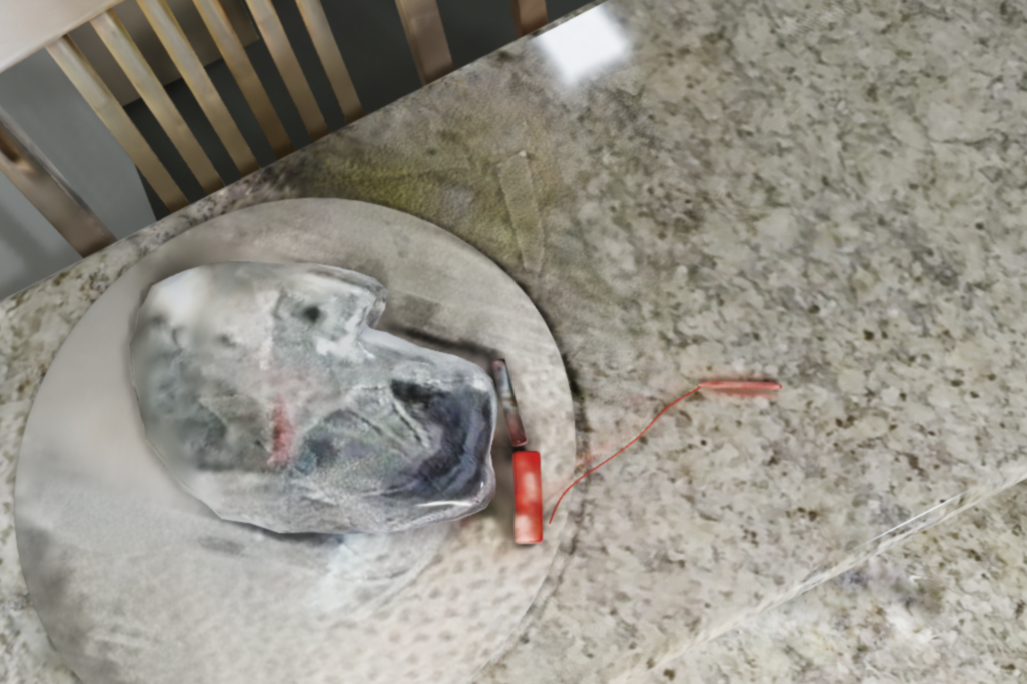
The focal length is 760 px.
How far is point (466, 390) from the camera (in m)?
0.53
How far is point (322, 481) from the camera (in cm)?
52.0
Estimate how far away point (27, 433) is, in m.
0.60
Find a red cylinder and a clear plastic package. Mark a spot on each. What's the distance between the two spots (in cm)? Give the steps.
Red cylinder: pixel (526, 475), depth ≈ 51.7 cm
Clear plastic package: pixel (382, 421), depth ≈ 52.0 cm
Difference in the image plane ≈ 10.4 cm
Depth difference = 52.0 - 51.7 = 0.3 cm
Distance = √(difference in the image plane² + depth difference²) = √(10.4² + 0.3²) = 10.4 cm
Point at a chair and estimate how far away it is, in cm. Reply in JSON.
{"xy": [43, 0], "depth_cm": 65.4}
